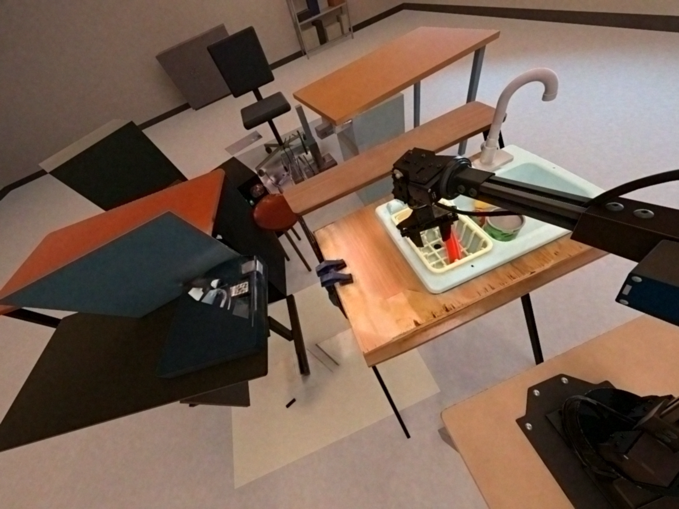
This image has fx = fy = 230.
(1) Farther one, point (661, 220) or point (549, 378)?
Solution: point (549, 378)
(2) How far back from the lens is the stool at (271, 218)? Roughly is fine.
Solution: 127 centimetres
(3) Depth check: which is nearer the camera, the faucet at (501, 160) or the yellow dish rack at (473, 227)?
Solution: the yellow dish rack
